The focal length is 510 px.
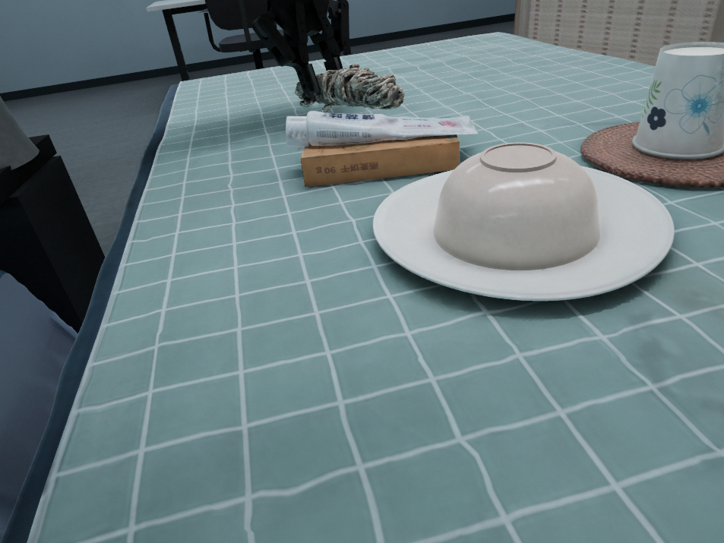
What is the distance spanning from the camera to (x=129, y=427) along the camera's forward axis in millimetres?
251

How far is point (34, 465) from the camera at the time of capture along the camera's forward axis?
0.244 m

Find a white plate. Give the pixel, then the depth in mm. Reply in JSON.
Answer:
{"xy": [646, 241], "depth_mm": 328}

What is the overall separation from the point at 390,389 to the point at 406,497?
5.9cm

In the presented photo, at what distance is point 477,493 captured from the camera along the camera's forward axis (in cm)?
20.5

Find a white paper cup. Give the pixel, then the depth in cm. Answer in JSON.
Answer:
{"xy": [674, 91], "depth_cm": 41.7}

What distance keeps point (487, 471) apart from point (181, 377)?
165 millimetres

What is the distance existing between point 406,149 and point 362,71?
0.595 feet

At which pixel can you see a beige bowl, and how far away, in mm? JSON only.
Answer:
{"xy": [541, 218], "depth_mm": 315}

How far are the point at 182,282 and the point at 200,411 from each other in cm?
13.4

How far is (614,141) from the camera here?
487mm

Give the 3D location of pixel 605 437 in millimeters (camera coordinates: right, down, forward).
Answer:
(105, 71, 221)

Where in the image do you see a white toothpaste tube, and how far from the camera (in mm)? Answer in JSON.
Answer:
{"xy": [370, 127], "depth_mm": 487}

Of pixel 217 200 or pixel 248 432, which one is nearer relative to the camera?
pixel 248 432

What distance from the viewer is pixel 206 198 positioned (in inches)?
19.33

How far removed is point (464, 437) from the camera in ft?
0.748

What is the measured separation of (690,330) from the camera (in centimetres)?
27.0

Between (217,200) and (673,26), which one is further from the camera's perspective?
(673,26)

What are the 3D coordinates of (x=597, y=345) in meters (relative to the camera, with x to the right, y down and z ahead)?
(0.123, 0.038, 0.268)

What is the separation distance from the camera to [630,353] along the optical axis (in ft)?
0.854

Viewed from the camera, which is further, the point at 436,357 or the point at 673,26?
the point at 673,26
